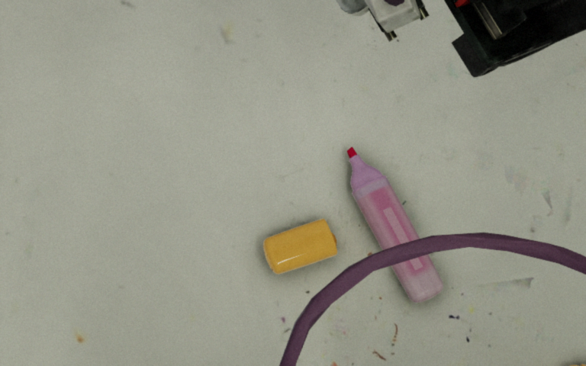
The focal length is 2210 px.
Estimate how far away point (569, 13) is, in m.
1.07
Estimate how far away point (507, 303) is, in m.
1.35
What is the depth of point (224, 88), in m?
1.37
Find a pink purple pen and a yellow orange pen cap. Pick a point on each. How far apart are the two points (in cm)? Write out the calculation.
Pink purple pen: at (363, 184), depth ≈ 134.4 cm
Yellow orange pen cap: at (313, 235), depth ≈ 132.8 cm
Gap across the image ≈ 4.4 cm
Depth gap = 134.4 - 132.8 = 1.6 cm
Straight-line distance = √(gap across the image² + depth gap²) = √(4.4² + 1.6²) = 4.7 cm
